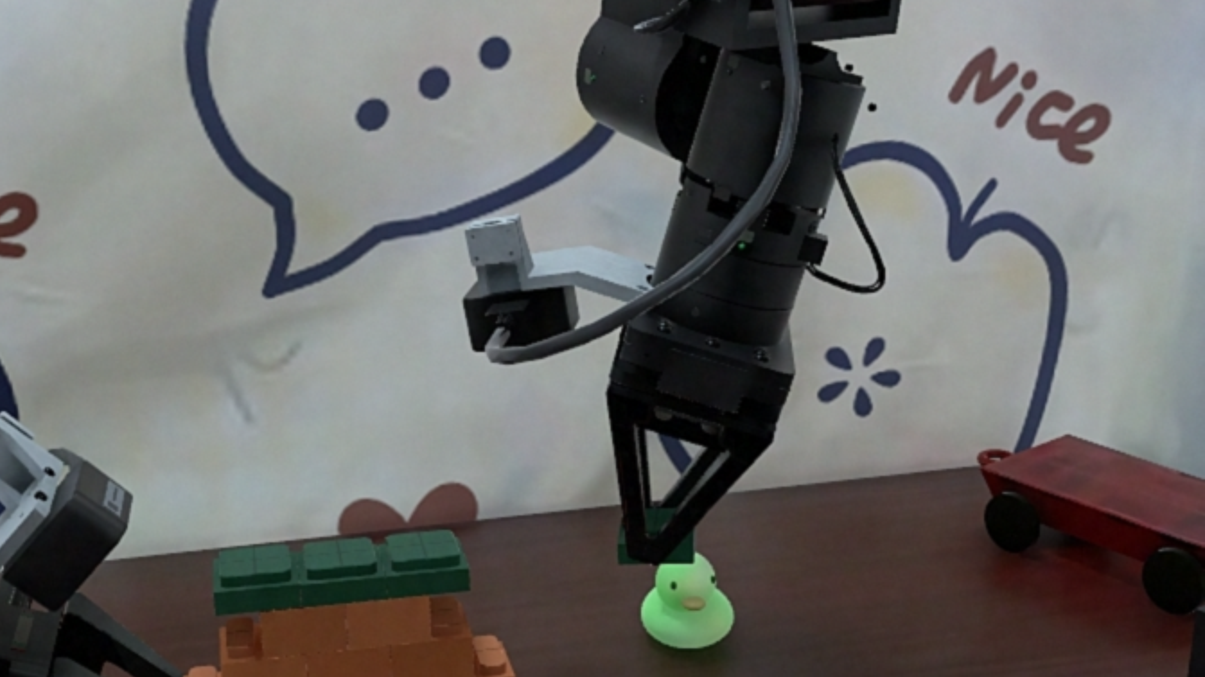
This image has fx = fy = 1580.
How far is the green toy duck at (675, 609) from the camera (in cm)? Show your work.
Physical size ≈ 4.0 cm
Edges: (644, 625), (717, 589)
Size in pixels = √((717 - 644)² + (625 - 589)²) = 81 px
Depth = focal length · physical size / size in pixels = 1580 · 4.0 / 81 = 78.0 cm
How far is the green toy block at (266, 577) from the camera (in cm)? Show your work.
Physical size ≈ 3.1 cm
Edges: (214, 583), (297, 574)
Size in pixels = √((297 - 214)² + (583 - 574)²) = 83 px
Depth = focal length · physical size / size in pixels = 1580 · 3.1 / 83 = 59.0 cm
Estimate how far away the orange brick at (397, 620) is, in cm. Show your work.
Physical size ≈ 3.1 cm
Edges: (346, 626), (430, 617)
Size in pixels = √((430 - 346)² + (626 - 617)²) = 84 px
Depth = focal length · physical size / size in pixels = 1580 · 3.1 / 84 = 58.3 cm
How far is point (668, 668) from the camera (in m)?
0.745
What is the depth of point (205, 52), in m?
0.778
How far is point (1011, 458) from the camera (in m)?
0.881
